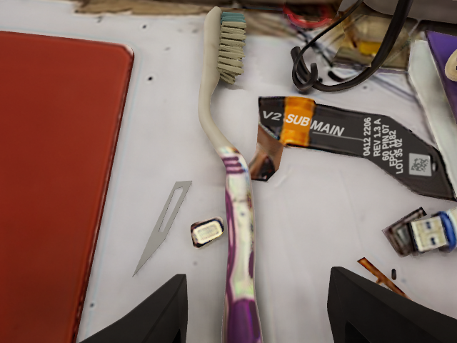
how far from the small thin scalpel blade are the gripper tips right now
I need it in centimetres. around 5.2 cm
I need to line up with the black cord at (311, 80). How far sideways? I need it in centimetres. right by 2.7 cm
Gripper needs to face the spot at pixel (66, 199). What's the shift across and up/down? I need it in centimetres. left by 7.1 cm, up by 0.8 cm
Figure out the three-component gripper-frame offset to the spot at pixel (114, 126). I need it in centimetres. left by 5.5 cm, up by 3.2 cm, forward by 6.3 cm
What depth would a depth sensor at the camera report for the small white usb connector? I need it in centimetres. around 13.4 cm
Under 4 cm from my fingertips to the spot at pixel (401, 249)? True or false? false
gripper has to go right for the small white usb connector? True or false? true
